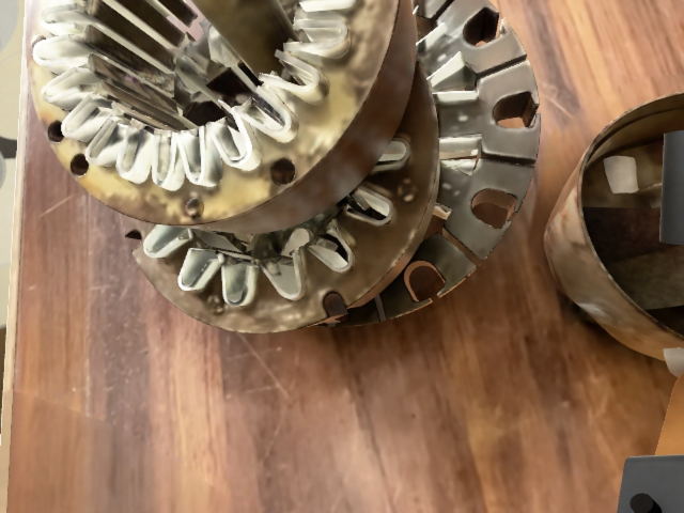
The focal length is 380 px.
camera proximity the spot at 655,508 vs the off-white scrap at 622,168: the spot at 655,508
camera proximity the spot at 456,180 vs the stator at 342,78: the stator at 342,78
camera proximity the spot at 493,348 vs the spot at 632,106: the spot at 493,348
camera proximity the spot at 612,197 vs the spot at 238,179: the spot at 238,179
the spot at 371,464 camera depth: 14 cm
the spot at 371,464 to the off-white scrap at 622,168 dist: 16 cm
true distance the spot at 632,106 to the stator at 342,78: 17 cm
point-to-point distance the spot at 655,508–the spot at 612,197: 13 cm
